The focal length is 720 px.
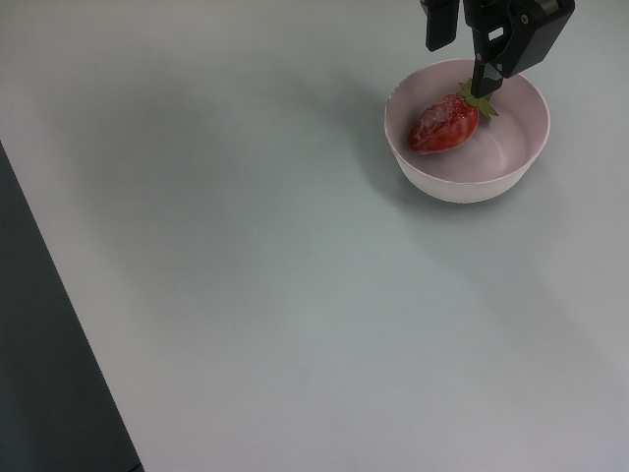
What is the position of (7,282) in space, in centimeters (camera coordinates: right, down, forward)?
(-62.2, 9.4, 145.7)

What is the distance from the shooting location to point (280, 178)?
0.57 meters

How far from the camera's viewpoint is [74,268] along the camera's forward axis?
1.796ft

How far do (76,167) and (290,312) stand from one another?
9.10 inches

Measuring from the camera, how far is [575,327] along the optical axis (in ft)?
1.57

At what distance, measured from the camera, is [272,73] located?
0.63m

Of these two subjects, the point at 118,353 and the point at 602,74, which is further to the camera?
the point at 602,74

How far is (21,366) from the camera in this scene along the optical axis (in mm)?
1356

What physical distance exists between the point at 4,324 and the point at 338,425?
1.13 metres

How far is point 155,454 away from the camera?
0.47m

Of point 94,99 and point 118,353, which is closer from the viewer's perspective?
point 118,353

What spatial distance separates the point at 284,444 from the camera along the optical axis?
460 millimetres

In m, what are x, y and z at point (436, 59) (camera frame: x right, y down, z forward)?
(0.105, -0.151, 0.617)

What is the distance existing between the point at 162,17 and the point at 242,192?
226mm

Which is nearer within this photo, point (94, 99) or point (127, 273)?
point (127, 273)

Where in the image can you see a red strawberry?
(436, 129)

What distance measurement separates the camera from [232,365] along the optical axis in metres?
0.49

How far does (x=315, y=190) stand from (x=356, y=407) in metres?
0.18
